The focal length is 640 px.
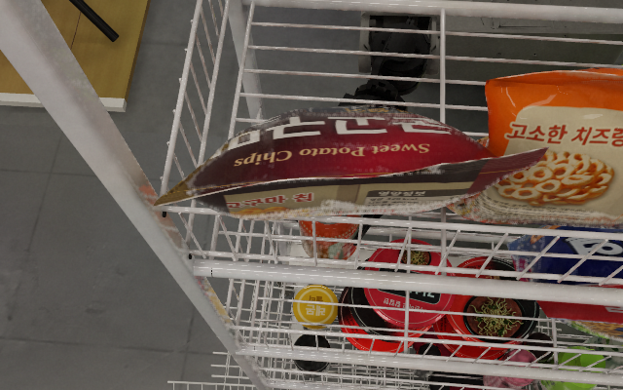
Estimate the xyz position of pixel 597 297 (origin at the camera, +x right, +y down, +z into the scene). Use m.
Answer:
(0.192, 0.069, 0.429)

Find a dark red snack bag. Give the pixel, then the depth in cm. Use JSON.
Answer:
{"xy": [448, 167], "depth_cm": 26.3}

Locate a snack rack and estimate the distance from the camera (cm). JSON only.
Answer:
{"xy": [53, 76], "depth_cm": 22.6}

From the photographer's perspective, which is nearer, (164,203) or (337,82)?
(164,203)

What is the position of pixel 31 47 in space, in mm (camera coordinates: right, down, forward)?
(-92, -49, 211)

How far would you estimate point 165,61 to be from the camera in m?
1.66

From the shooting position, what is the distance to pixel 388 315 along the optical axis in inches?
30.57

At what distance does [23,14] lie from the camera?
0.20 metres

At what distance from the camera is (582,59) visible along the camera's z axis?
144.0cm

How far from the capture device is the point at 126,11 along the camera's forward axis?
1707mm

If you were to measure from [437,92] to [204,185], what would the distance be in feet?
4.57

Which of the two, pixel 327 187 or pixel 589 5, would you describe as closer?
pixel 327 187

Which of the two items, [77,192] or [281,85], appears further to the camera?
[281,85]

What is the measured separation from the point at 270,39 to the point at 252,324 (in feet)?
3.68

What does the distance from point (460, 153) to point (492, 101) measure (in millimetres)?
26

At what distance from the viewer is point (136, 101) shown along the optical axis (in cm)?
160.7

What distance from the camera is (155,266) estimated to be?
4.654 ft

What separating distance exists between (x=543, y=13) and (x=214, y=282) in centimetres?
101.3

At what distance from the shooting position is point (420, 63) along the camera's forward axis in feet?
2.29
